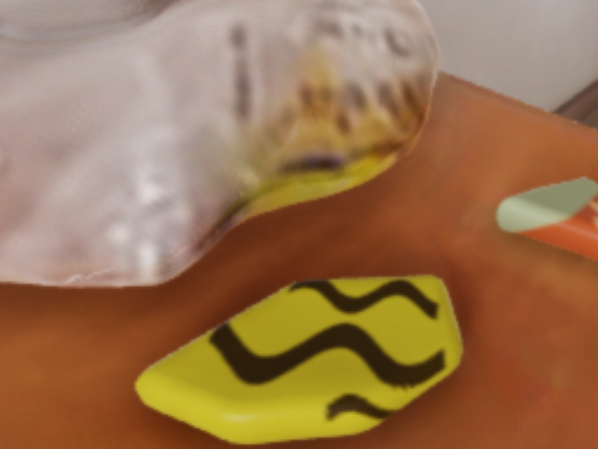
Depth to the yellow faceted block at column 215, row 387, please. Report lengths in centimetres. Around 15.3 cm.
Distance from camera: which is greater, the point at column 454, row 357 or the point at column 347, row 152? The point at column 347, row 152.
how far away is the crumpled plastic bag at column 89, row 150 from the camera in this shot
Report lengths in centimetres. Around 19.0 cm.
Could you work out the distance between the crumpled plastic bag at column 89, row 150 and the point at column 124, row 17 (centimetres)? Around 4.9 cm.
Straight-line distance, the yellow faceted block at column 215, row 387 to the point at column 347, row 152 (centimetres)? Around 8.1 cm.
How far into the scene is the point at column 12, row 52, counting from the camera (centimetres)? Around 21.3 cm.
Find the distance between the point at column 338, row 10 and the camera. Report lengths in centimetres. Around 20.6 cm.
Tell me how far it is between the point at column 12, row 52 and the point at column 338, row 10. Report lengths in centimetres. Around 9.1 cm.
